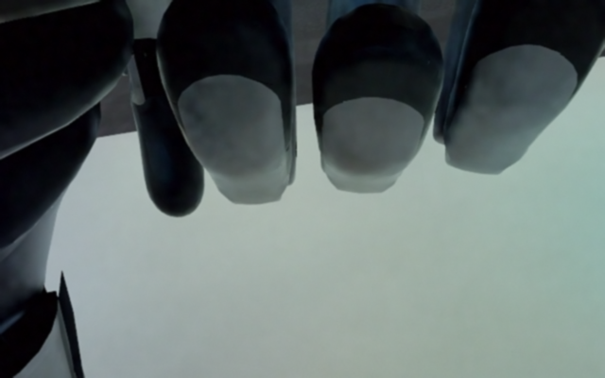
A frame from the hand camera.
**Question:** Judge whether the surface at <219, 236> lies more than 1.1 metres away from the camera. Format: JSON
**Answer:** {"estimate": false}

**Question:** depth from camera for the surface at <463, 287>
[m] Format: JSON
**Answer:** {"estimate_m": 0.403}

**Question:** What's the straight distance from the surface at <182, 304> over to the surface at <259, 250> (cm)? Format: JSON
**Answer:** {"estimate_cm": 7.8}

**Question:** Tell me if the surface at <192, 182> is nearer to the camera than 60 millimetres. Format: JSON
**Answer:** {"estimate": false}

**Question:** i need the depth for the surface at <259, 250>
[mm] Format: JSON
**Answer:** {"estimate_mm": 487}

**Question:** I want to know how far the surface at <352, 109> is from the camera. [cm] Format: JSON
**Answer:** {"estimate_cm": 5.9}

